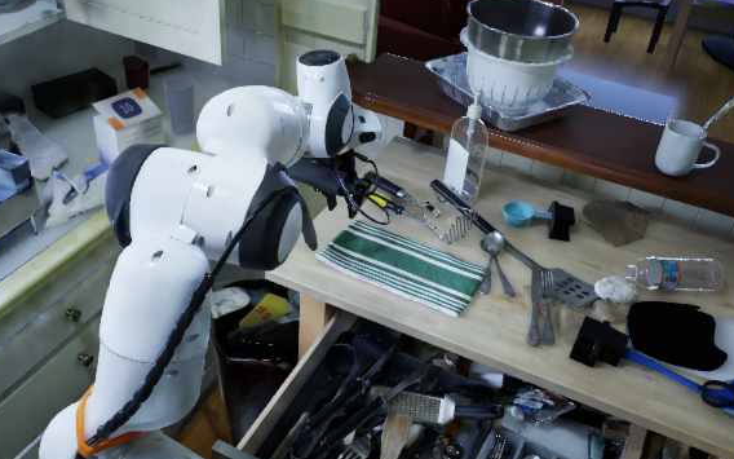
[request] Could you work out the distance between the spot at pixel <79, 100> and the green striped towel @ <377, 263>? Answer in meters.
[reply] 0.99 meters
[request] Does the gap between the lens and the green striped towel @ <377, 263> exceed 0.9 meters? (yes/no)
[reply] yes
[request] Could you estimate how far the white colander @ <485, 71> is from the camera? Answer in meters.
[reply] 1.64 meters
